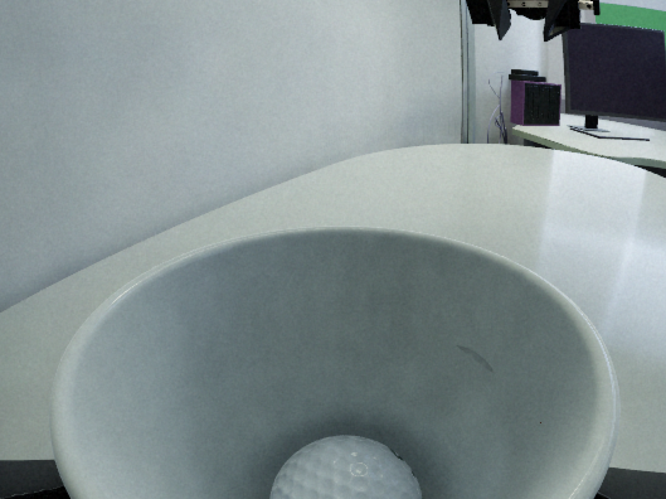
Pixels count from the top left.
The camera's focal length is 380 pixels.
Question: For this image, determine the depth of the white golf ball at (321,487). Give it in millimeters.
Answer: 79

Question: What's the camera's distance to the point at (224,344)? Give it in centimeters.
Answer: 8.7

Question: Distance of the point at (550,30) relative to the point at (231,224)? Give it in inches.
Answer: 20.9

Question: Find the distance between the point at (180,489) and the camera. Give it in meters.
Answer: 0.065

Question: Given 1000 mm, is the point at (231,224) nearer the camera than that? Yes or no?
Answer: yes

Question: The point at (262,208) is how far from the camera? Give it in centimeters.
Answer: 67.3

